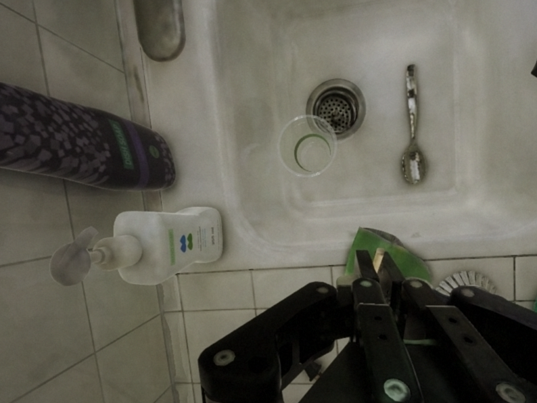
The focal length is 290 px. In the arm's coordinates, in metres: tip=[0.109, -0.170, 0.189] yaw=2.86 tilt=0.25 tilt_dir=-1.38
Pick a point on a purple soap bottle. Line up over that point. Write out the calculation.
Purple soap bottle: at (30, 124)
Where the gripper would land: (359, 230)
Error right in the picture ≈ -0.253 m
Error up in the picture ≈ 0.089 m
Picture right, in the arm's axes = (cos(yaw), sin(yaw)) = (cos(2.86), sin(2.86)) = (-0.961, 0.278)
Picture up, in the arm's axes = (-sin(yaw), cos(yaw)) = (-0.278, -0.961)
Move = error right * picture right + error up * picture up = -0.253 * (-0.961, 0.278) + 0.089 * (-0.278, -0.961) = (0.218, -0.156) m
New position = tip + move = (0.109, -0.170) + (0.218, -0.156) = (0.327, -0.326) m
Distance to move = sqrt(0.218^2 + (-0.156)^2) = 0.268 m
Already lined up (within 0.02 m)? 0.268 >= 0.02, so no
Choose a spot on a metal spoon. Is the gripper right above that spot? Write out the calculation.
Metal spoon: at (411, 170)
Where the gripper would land: (359, 230)
Error right in the picture ≈ 0.096 m
Error up in the picture ≈ 0.094 m
Picture right, in the arm's axes = (cos(yaw), sin(yaw)) = (cos(2.86), sin(2.86)) = (-0.961, 0.278)
Picture up, in the arm's axes = (-sin(yaw), cos(yaw)) = (-0.278, -0.961)
Move = error right * picture right + error up * picture up = 0.096 * (-0.961, 0.278) + 0.094 * (-0.278, -0.961) = (-0.118, -0.064) m
New position = tip + move = (0.109, -0.170) + (-0.118, -0.064) = (-0.009, -0.234) m
Distance to move = sqrt((-0.118)^2 + (-0.064)^2) = 0.134 m
Lined up (within 0.02 m)? 0.134 >= 0.02, so no
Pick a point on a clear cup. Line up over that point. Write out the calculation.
Clear cup: at (325, 149)
Where the gripper would land: (359, 230)
Error right in the picture ≈ -0.064 m
Error up in the picture ≈ 0.135 m
Picture right, in the arm's axes = (cos(yaw), sin(yaw)) = (cos(2.86), sin(2.86)) = (-0.961, 0.278)
Picture up, in the arm's axes = (-sin(yaw), cos(yaw)) = (-0.278, -0.961)
Move = error right * picture right + error up * picture up = -0.064 * (-0.961, 0.278) + 0.135 * (-0.278, -0.961) = (0.024, -0.148) m
New position = tip + move = (0.109, -0.170) + (0.024, -0.148) = (0.133, -0.318) m
Distance to move = sqrt(0.024^2 + (-0.148)^2) = 0.150 m
Already lined up (within 0.02 m)? 0.150 >= 0.02, so no
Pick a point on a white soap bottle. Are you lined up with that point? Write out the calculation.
White soap bottle: at (170, 234)
Where the gripper would land: (359, 230)
Error right in the picture ≈ -0.188 m
Error up in the picture ≈ 0.001 m
Picture right, in the arm's axes = (cos(yaw), sin(yaw)) = (cos(2.86), sin(2.86)) = (-0.961, 0.278)
Picture up, in the arm's axes = (-sin(yaw), cos(yaw)) = (-0.278, -0.961)
Move = error right * picture right + error up * picture up = -0.188 * (-0.961, 0.278) + 0.001 * (-0.278, -0.961) = (0.180, -0.053) m
New position = tip + move = (0.109, -0.170) + (0.180, -0.053) = (0.289, -0.223) m
Distance to move = sqrt(0.180^2 + (-0.053)^2) = 0.188 m
Lined up (within 0.02 m)? 0.188 >= 0.02, so no
